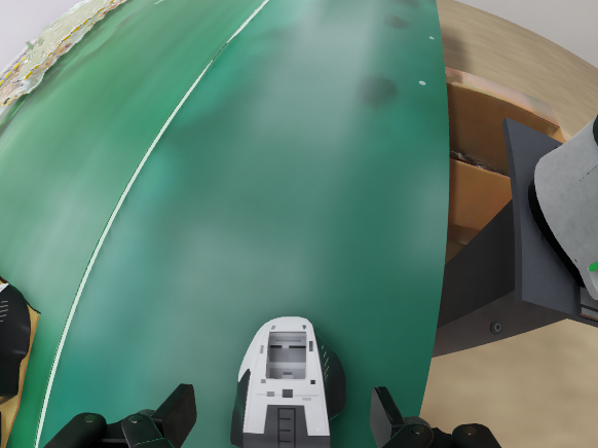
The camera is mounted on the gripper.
**Whether the brown cardboard sheet at x=11, y=409 is to the gripper's right.**
no

**Identify whether the spot at pixel x=516, y=153 is left or right of the gripper in the image.**
right

**Fingertips to the spot at pixel x=519, y=182, what's the distance? Give it in m. Number only.**
0.300

